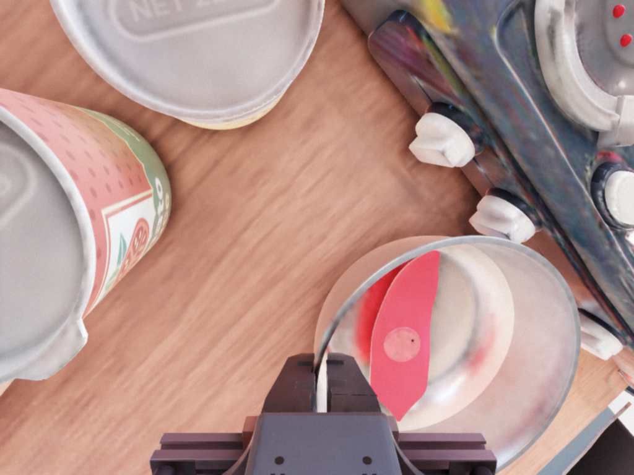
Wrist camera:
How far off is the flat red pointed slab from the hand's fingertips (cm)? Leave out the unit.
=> 4.3
